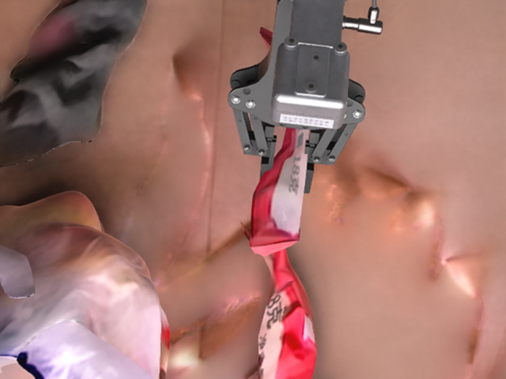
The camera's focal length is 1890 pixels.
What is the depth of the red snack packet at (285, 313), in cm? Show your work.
Actual size ~ 3.5 cm
Endpoints: (264, 313), (312, 313)
Size in pixels = 312 - 264 = 48 px
Distance = focal length * actual size / size in pixels = 1890 * 3.5 / 48 = 137.8 cm
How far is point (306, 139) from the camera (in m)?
1.266
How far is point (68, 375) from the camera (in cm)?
119.4
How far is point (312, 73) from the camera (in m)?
1.092
